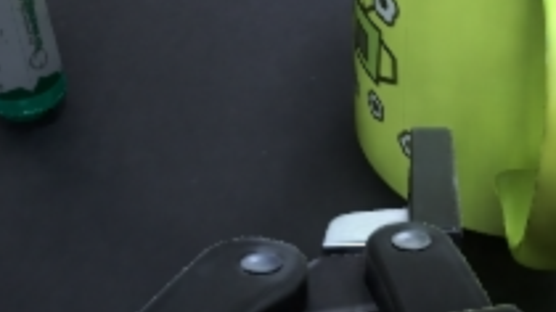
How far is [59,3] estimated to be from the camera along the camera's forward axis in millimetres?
297

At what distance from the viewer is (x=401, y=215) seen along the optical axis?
0.141 metres

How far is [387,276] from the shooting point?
0.385ft

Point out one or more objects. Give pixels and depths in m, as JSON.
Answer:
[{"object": "yellow green mug", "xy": [491, 17], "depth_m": 0.179}]

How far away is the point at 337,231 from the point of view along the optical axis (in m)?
0.138

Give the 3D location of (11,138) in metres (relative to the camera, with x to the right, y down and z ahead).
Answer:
(-0.065, -0.005, 0.254)

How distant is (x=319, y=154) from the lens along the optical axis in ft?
0.799

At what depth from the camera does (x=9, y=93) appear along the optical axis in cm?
24.7

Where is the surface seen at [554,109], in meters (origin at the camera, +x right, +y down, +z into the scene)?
(0.043, -0.007, 0.148)

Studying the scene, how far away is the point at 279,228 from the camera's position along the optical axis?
22.6 centimetres

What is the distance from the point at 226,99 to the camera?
0.857 ft
